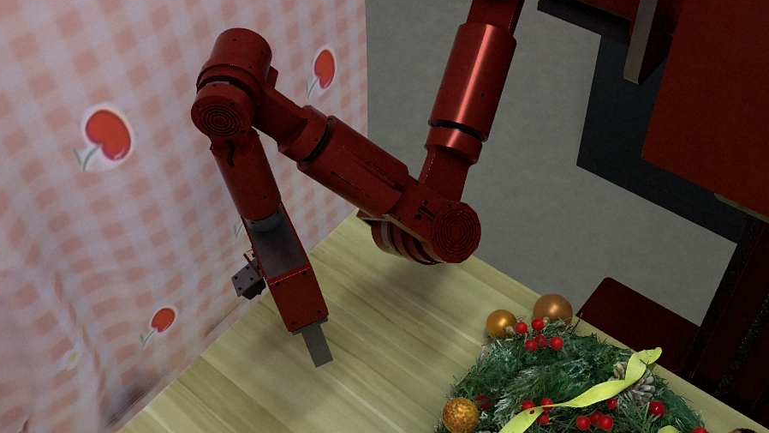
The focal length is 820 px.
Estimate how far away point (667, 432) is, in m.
0.834
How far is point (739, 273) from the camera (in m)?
1.167
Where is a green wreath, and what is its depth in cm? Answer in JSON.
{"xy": [568, 375], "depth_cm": 91.1}
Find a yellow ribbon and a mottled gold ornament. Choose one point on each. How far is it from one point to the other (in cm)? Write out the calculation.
Yellow ribbon: at (638, 368), depth ≈ 87.3 cm
Mottled gold ornament: at (456, 418), depth ≈ 85.0 cm
Gap across the image ≈ 20.3 cm
Depth gap = 87.3 - 85.0 = 2.3 cm
Straight-line distance = √(gap across the image² + depth gap²) = √(20.3² + 2.3²) = 20.4 cm
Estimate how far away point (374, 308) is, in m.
1.039
